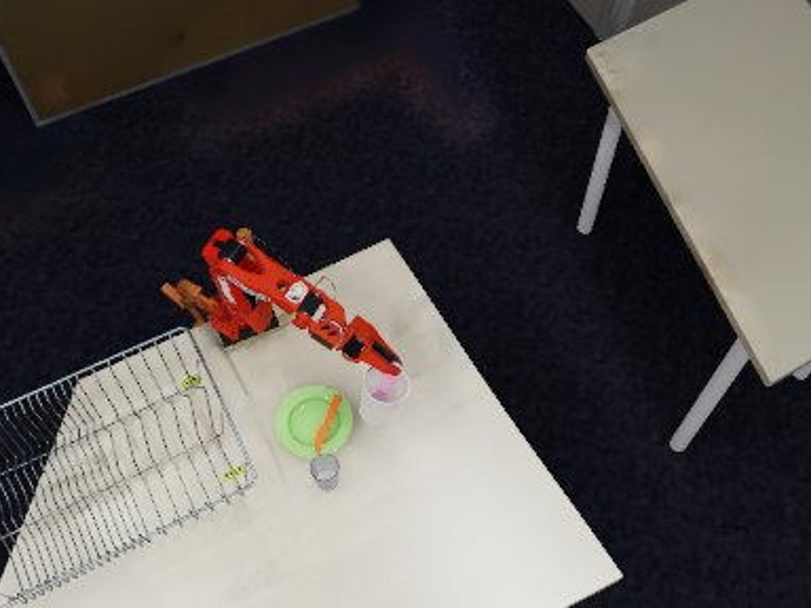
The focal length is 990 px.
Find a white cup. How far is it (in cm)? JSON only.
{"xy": [372, 378], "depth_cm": 153.1}
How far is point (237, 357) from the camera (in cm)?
169.6
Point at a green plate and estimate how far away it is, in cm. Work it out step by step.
Location: (294, 410)
Endpoints: (275, 422), (352, 422)
Apparent span = 352 - 275 = 77 px
Real span ~ 12.6 cm
Distance from the camera = focal length * real span / apparent span = 990 * 12.6 / 77 = 162.0 cm
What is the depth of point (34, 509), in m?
1.558
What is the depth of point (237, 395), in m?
1.663
